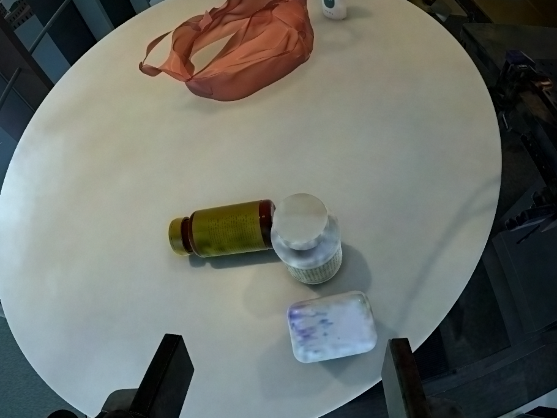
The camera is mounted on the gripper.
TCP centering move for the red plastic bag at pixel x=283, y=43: Left 0.028 m, up 0.146 m.
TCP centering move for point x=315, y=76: Right 0.014 m, up 0.101 m.
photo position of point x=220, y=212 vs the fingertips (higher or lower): Higher.
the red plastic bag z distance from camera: 0.371 m.
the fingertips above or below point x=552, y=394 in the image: Above.
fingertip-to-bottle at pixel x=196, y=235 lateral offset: Left 0.099 m.
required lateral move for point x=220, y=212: Left.
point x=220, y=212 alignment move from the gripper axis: Left 0.077 m, down 0.023 m.
